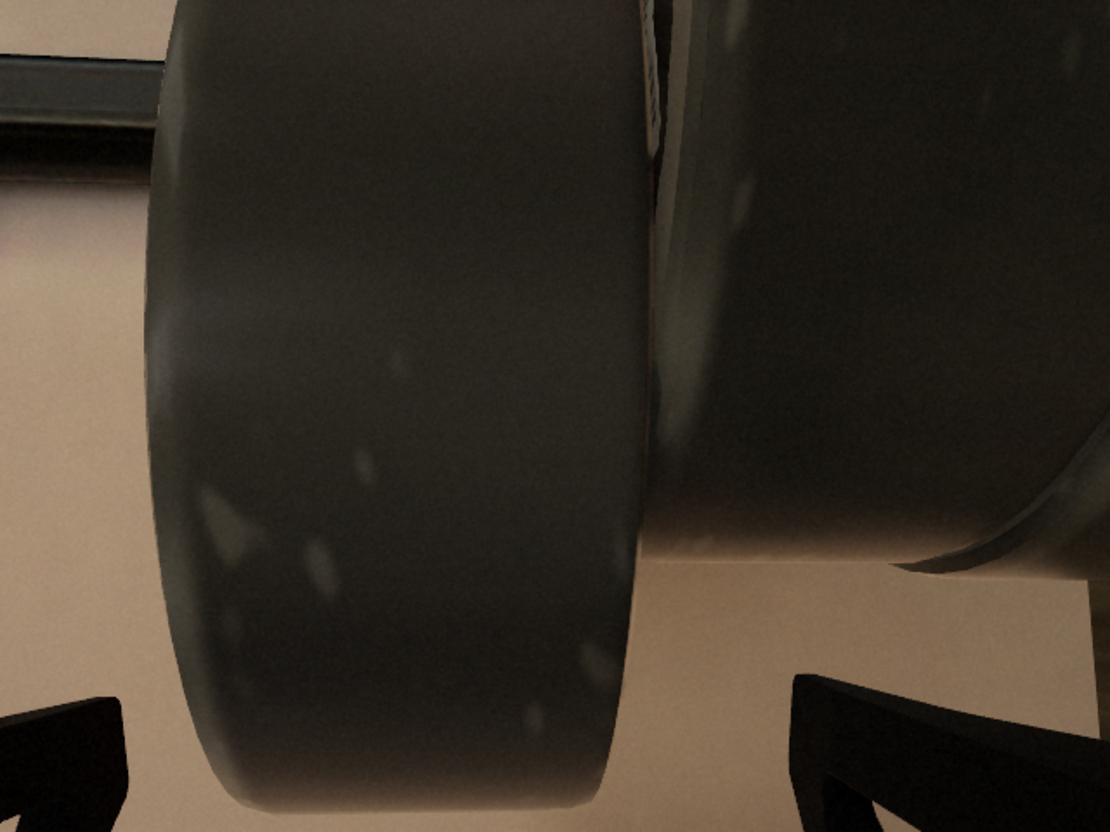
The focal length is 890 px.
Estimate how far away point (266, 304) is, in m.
0.085
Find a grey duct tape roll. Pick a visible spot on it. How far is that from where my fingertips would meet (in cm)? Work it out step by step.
Where the fingertips would meet: at (457, 730), depth ≈ 12.0 cm
Grey duct tape roll: at (332, 326), depth ≈ 8.5 cm
Forward = object depth - fingertip depth = 8.5 - 12.0 = -3.5 cm
Right of the fingertips ≈ -0.8 cm
Down from the fingertips ≈ -5.1 cm
Distance = sqrt(forward^2 + right^2 + down^2) = sqrt((-3.5)^2 + (-0.8)^2 + (-5.1)^2) = 6.2 cm
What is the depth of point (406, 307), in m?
0.086
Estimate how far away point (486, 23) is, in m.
0.092
